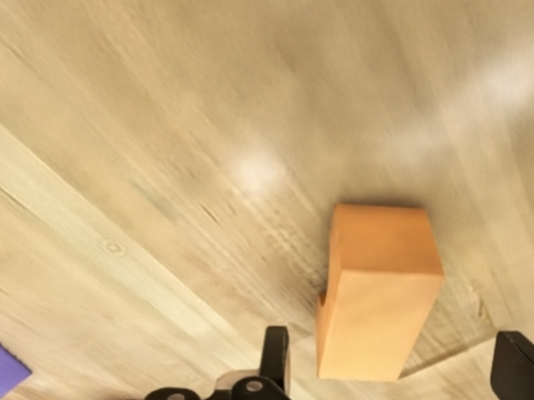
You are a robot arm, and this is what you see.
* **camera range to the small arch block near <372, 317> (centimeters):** 17.9
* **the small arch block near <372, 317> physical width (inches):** 1.6
